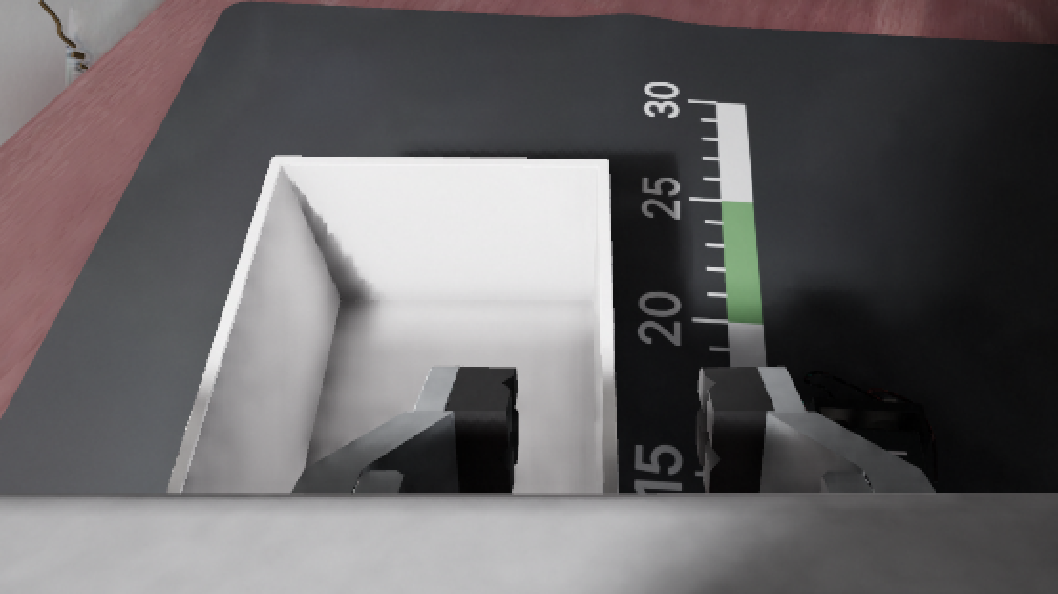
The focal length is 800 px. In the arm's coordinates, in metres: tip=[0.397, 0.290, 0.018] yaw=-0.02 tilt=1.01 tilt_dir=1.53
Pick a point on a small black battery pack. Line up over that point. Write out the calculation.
Small black battery pack: at (875, 426)
Where the gripper would land: (604, 439)
Offset right in the picture ≈ 0.074 m
Offset up in the picture ≈ 0.026 m
Picture right, in the arm's axes = (cos(yaw), sin(yaw)) = (cos(-0.02), sin(-0.02)) = (1.000, -0.020)
Picture up, in the arm's axes = (-sin(yaw), cos(yaw)) = (0.020, 1.000)
Move = offset right · picture right + offset up · picture up = 0.074 · (1.000, -0.020) + 0.026 · (0.020, 1.000) = (0.075, 0.025) m
New position = tip + move = (0.397, 0.290) + (0.075, 0.025) = (0.472, 0.315) m
Distance to move = √(0.075² + 0.025²) = 0.079 m
Lined up before moving (within 0.02 m)? 0.079 ≥ 0.02, so no
